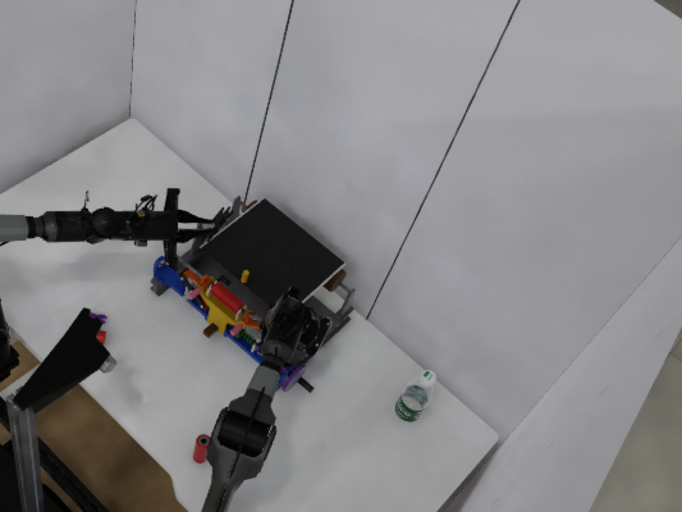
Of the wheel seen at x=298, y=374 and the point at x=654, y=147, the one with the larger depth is the wheel seen at x=298, y=374.
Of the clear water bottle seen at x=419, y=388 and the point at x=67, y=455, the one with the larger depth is the point at x=67, y=455.
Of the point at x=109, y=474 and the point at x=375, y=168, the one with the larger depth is the point at x=109, y=474.
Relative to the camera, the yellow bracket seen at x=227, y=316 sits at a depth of 193 cm.
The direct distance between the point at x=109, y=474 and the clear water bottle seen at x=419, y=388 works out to 110 cm.
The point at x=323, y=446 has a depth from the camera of 193 cm.
